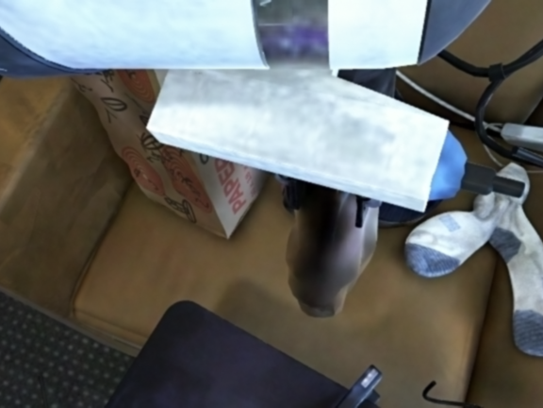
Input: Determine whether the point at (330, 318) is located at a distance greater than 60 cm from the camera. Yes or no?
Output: Yes
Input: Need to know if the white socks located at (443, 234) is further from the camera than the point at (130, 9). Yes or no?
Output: Yes
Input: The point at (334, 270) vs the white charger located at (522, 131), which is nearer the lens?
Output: The point at (334, 270)
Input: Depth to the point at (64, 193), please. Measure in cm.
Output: 81.6 cm
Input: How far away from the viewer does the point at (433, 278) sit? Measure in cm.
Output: 84.5 cm
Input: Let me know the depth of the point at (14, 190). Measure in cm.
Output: 71.8 cm
